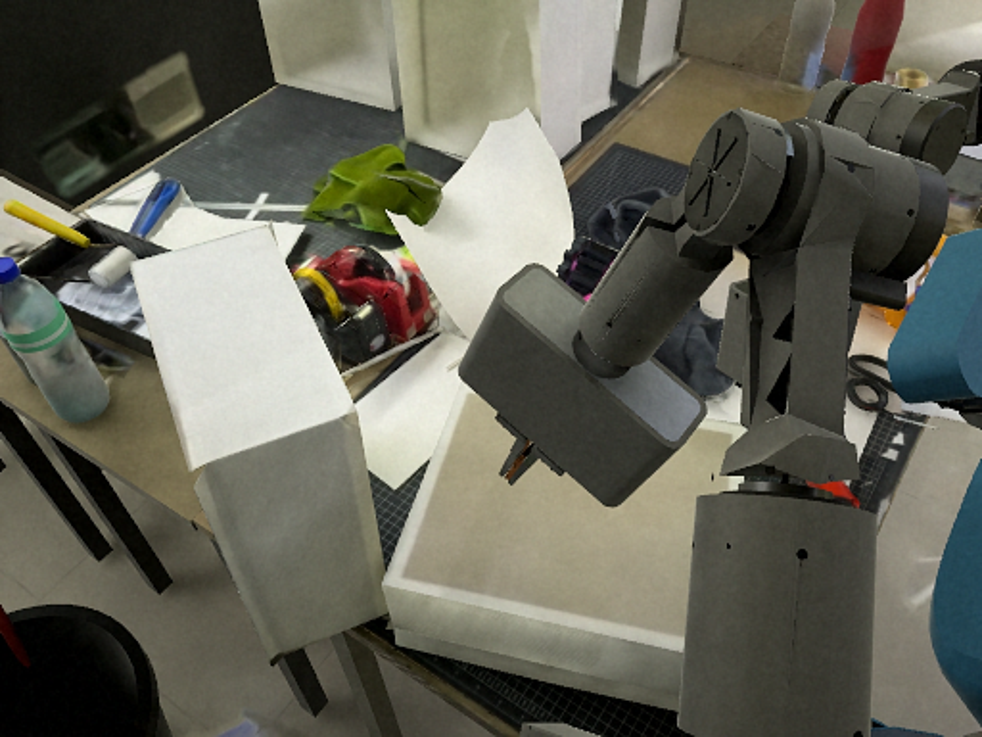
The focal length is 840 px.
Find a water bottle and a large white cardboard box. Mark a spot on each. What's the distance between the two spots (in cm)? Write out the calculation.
Water bottle: pixel (54, 332), depth ≈ 95.2 cm
Large white cardboard box: pixel (215, 327), depth ≈ 69.9 cm
Offset in the image plane ≈ 26.5 cm
Depth offset = 95.2 − 69.9 = 25.3 cm
Distance = √(offset in the image plane² + depth offset²) = √(26.5² + 25.3²) = 36.6 cm
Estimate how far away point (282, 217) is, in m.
1.313
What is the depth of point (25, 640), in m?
1.362
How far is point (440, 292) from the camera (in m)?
1.081
